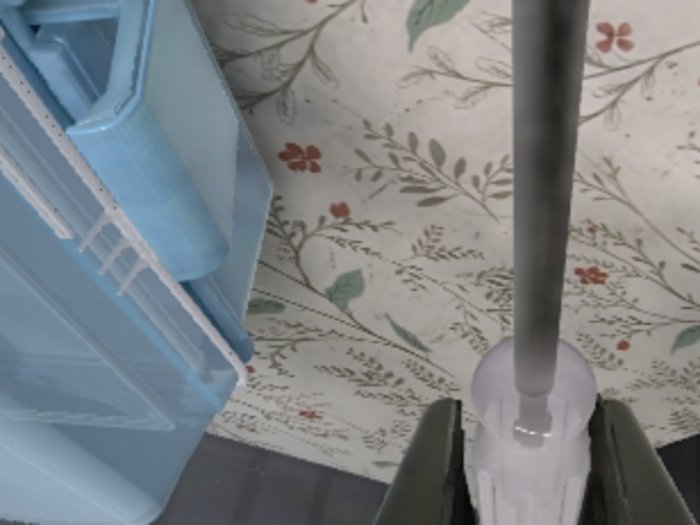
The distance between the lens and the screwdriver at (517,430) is 0.086 meters.
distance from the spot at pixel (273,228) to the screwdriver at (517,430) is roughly 0.269 meters
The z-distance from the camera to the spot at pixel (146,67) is 0.155 meters.
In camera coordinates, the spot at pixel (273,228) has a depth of 0.349 meters.
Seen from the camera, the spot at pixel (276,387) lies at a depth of 0.496 meters.
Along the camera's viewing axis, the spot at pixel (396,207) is 0.318 meters out.
